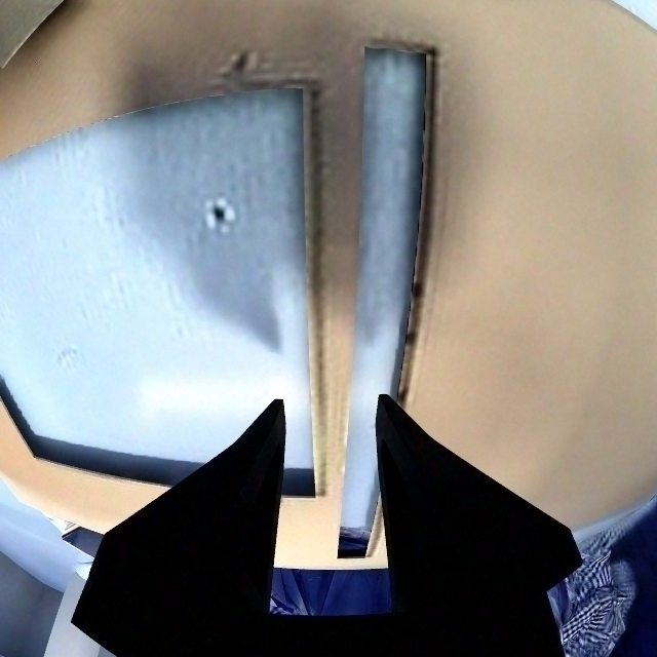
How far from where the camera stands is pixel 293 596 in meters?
0.205

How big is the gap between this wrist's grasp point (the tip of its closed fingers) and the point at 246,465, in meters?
0.049

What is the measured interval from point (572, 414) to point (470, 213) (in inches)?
4.64

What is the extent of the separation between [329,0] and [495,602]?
13.7 centimetres

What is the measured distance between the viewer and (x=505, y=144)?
85 mm

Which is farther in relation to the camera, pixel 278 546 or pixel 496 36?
pixel 278 546

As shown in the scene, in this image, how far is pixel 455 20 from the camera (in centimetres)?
6.7

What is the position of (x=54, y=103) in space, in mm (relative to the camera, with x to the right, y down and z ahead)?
(-95, -79, 73)

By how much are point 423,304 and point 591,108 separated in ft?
0.318

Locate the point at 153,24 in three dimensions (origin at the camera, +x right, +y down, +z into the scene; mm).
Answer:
(-54, -94, 65)

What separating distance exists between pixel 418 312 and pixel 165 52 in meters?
0.118

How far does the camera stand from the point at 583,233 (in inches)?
3.82

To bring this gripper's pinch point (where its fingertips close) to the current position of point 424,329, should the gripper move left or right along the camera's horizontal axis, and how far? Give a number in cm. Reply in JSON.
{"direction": "right", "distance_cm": 3.2}

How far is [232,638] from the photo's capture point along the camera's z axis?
3.0cm

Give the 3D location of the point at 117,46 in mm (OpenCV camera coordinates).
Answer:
(-67, -90, 67)

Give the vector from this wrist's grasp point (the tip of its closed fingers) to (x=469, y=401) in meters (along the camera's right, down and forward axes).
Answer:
(0.057, 0.002, 0.017)

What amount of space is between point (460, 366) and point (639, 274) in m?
0.094

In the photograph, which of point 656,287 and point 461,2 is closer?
point 461,2

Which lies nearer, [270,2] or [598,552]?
[270,2]

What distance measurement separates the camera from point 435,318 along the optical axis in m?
0.113

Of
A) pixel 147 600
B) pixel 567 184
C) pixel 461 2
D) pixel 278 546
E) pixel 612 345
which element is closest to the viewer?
pixel 147 600

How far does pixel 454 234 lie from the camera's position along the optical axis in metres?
0.099

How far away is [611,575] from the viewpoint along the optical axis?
0.736ft

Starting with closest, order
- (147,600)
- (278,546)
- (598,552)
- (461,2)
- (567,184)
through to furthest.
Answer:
(147,600)
(461,2)
(567,184)
(278,546)
(598,552)

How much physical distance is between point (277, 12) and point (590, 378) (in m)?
0.189

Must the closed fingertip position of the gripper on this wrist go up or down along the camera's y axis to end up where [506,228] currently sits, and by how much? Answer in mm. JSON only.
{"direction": "up", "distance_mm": 61}

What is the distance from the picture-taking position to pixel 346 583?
0.686ft
